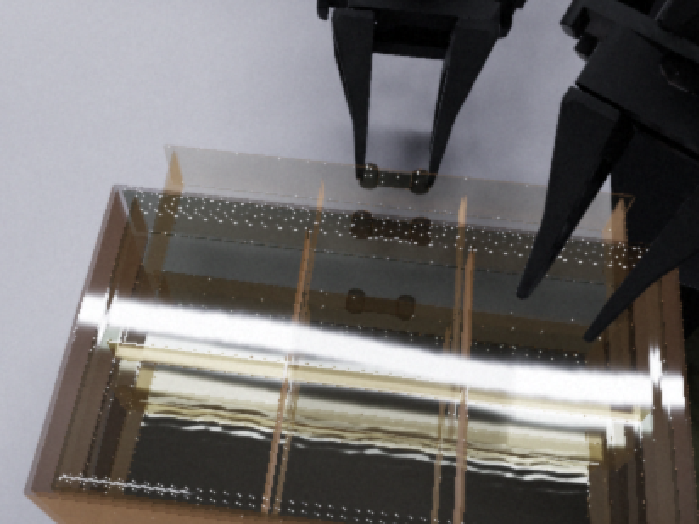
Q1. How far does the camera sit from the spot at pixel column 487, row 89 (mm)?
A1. about 519mm

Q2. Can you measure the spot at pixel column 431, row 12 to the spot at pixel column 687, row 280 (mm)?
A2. about 598mm

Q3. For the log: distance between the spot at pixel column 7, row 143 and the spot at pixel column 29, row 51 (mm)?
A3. about 76mm

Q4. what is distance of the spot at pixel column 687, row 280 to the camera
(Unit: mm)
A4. about 868mm

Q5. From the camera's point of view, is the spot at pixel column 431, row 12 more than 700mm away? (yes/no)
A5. no

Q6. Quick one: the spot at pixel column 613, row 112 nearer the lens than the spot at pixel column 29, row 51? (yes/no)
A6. yes

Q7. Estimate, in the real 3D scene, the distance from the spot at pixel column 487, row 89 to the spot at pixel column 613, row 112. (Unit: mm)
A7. about 260mm

